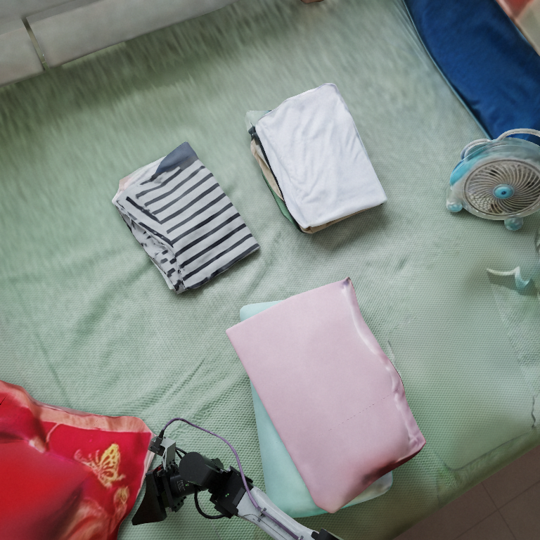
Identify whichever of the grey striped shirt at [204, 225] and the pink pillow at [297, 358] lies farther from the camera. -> grey striped shirt
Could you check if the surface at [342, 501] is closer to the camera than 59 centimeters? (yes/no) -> no
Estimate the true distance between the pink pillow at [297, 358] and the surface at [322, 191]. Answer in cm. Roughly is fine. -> 45
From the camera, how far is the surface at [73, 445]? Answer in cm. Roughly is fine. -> 115
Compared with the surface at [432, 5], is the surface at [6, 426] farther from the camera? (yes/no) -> no
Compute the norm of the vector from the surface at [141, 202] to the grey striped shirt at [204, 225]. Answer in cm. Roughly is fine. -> 18
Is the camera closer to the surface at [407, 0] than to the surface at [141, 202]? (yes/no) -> no
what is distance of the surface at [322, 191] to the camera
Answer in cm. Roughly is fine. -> 135
